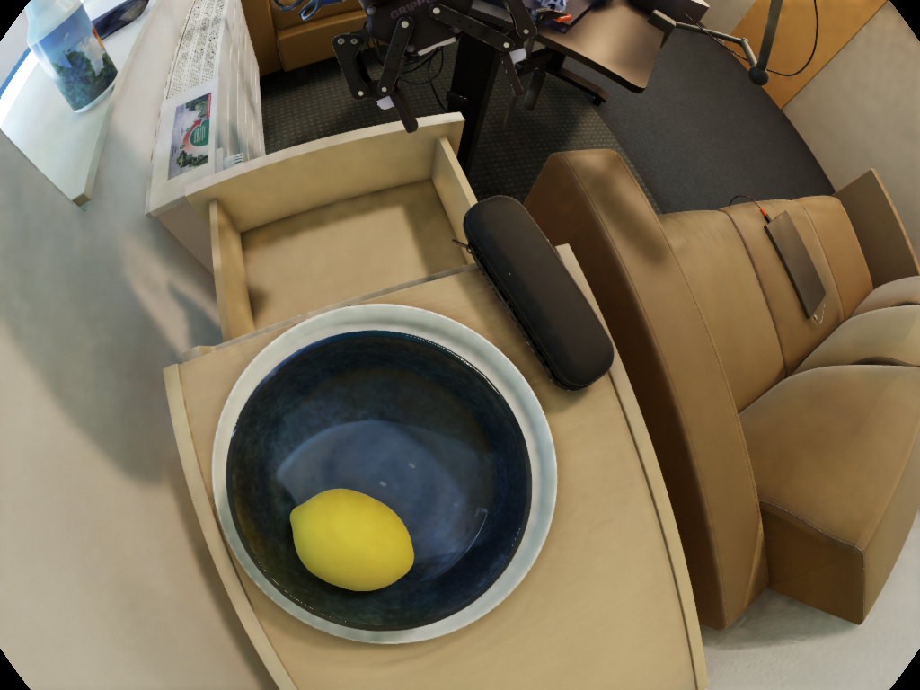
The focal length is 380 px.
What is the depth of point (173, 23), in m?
0.482
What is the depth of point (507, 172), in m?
1.263
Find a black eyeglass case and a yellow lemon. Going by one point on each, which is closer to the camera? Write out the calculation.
Black eyeglass case: pixel (551, 328), depth ~ 28.6 cm
Yellow lemon: pixel (339, 553), depth ~ 18.3 cm
Compare the depths: 18.3 < 28.6
Answer: yellow lemon
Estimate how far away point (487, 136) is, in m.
1.300
